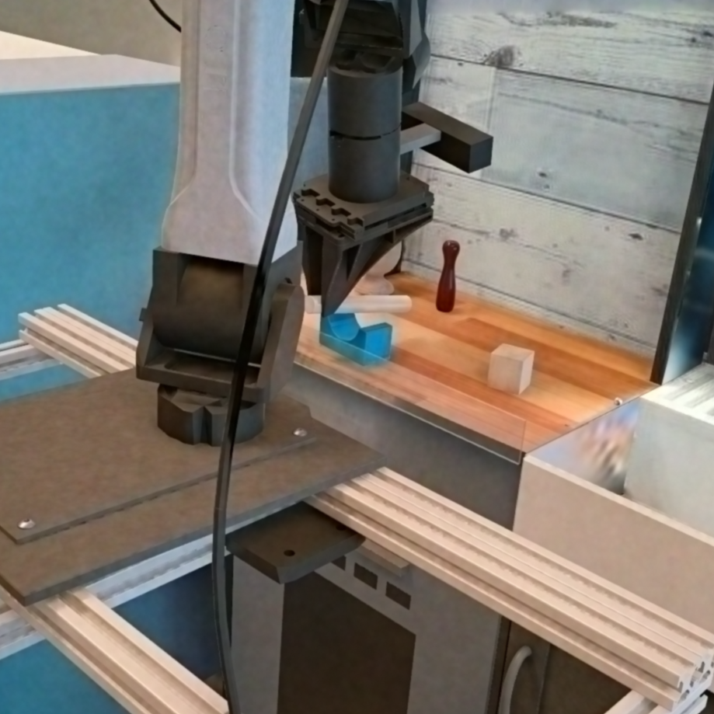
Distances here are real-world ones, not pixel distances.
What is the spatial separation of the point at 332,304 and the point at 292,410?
244mm

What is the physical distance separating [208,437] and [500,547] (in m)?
0.173

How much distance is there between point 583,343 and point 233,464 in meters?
0.507

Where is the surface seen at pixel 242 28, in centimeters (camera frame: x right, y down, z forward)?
(-5.7, -16.5, 53.6)

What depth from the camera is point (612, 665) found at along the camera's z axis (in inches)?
19.10

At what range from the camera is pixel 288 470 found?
58.6 centimetres

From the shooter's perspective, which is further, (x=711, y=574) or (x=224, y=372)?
(x=711, y=574)

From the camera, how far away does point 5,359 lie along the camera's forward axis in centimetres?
77.5

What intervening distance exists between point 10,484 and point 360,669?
53.5 centimetres

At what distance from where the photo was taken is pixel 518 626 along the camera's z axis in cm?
84.2

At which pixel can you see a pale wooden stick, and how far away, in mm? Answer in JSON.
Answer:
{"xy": [383, 304], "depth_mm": 932}

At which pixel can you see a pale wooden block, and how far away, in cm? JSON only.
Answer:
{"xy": [518, 374], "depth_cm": 86.9}

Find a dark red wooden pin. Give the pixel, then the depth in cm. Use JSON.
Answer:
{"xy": [444, 289], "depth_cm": 103.7}

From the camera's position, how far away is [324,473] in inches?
23.06

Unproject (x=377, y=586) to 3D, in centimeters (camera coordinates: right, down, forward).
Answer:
(1.8, 20.4, 95.2)

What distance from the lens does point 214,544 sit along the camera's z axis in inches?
14.05

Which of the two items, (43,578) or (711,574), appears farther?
(711,574)

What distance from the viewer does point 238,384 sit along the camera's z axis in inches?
13.77

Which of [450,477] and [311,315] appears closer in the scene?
[450,477]

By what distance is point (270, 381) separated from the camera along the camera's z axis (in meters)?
0.589
